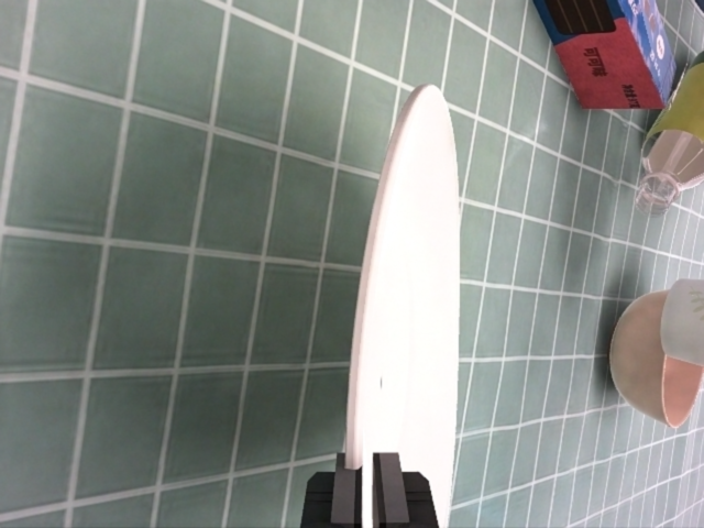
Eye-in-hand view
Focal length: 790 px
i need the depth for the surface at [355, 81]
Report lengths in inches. 14.5 in.
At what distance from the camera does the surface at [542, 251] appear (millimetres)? The camera is 547 mm from the surface at [542, 251].
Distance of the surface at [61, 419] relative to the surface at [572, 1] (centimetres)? approx 37.6 cm
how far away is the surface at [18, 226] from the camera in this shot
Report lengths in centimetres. That's 25.2 cm.
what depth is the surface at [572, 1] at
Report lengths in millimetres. Close to 477 mm.
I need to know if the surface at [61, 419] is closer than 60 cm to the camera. Yes
